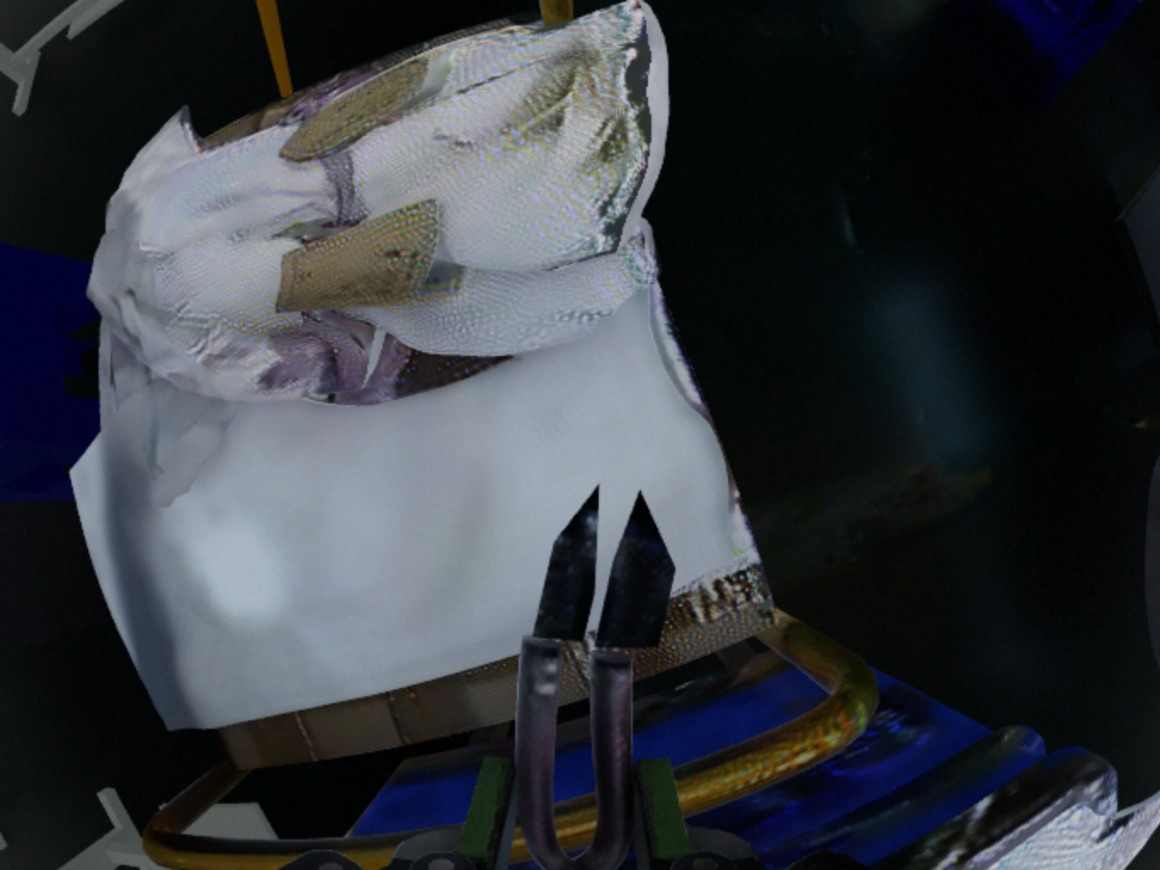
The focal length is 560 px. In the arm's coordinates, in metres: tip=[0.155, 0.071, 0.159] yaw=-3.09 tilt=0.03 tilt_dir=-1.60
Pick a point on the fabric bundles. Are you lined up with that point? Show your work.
Fabric bundles: pixel (575, 183)
Going straight down, the gripper lands at: (576, 592)
Error right in the picture ≈ 0.000 m
Error up in the picture ≈ 0.236 m
Picture right, in the arm's axes = (cos(yaw), sin(yaw)) = (cos(-3.09), sin(-3.09)) = (-0.999, -0.052)
Picture up, in the arm's axes = (-sin(yaw), cos(yaw)) = (0.052, -0.999)
Move = error right × picture right + error up × picture up = 0.000 × (-0.999, -0.052) + 0.236 × (0.052, -0.999) = (0.012, -0.236) m
Target = tip + move = (0.155, 0.071) + (0.012, -0.236) = (0.167, -0.165) m
Length of the move = √(0.012² + (-0.236)²) = 0.236 m
Lined up (within 0.02 m)? 0.236 ≥ 0.02, so no
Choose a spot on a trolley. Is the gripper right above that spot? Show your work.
Trolley: pixel (705, 780)
Going straight down, the gripper lands at: (576, 592)
Error right in the picture ≈ 0.060 m
Error up in the picture ≈ -0.069 m
Picture right, in the arm's axes = (cos(yaw), sin(yaw)) = (cos(-3.09), sin(-3.09)) = (-0.999, -0.052)
Picture up, in the arm's axes = (-sin(yaw), cos(yaw)) = (0.052, -0.999)
Move = error right × picture right + error up × picture up = 0.060 × (-0.999, -0.052) + (-0.069) × (0.052, -0.999) = (-0.064, 0.066) m
Target = tip + move = (0.155, 0.071) + (-0.064, 0.066) = (0.091, 0.137) m
Length of the move = √((-0.064)² + 0.066²) = 0.092 m
Lined up (within 0.02 m)? 0.092 ≥ 0.02, so no
